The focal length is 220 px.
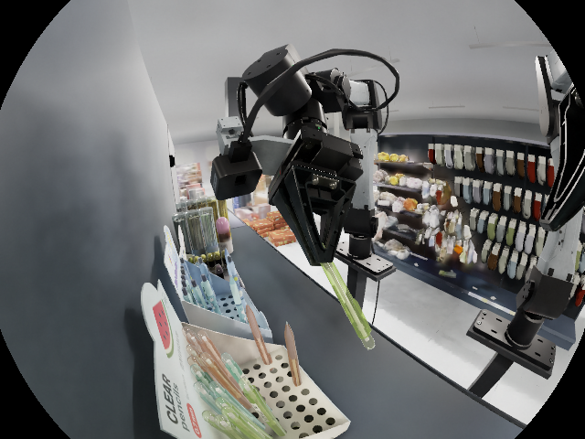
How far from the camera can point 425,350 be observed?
1.329 m

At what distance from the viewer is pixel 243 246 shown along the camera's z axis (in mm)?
768

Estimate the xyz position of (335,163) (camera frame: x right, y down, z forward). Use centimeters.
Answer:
(3.9, -5.0, 18.6)

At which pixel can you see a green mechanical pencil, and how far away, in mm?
(348, 301), 165 mm

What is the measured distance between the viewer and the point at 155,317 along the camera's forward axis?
0.127m

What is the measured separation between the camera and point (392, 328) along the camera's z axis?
166.2 centimetres

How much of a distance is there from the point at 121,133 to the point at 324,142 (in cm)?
20.8

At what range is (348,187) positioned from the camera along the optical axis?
0.204m

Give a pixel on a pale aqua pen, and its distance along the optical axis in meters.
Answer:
(237,302), 0.303 meters

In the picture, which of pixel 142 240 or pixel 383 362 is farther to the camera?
pixel 383 362

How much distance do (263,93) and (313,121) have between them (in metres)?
0.109

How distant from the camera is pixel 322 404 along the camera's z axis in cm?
18.7

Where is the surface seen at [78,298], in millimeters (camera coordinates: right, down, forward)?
(-104, 38, 62)

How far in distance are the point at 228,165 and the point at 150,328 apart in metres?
0.140

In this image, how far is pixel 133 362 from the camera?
9.5cm

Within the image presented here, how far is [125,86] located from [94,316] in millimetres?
238

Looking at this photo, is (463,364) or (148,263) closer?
(148,263)

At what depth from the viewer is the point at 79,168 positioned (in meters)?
0.080

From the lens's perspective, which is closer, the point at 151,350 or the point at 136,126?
the point at 151,350
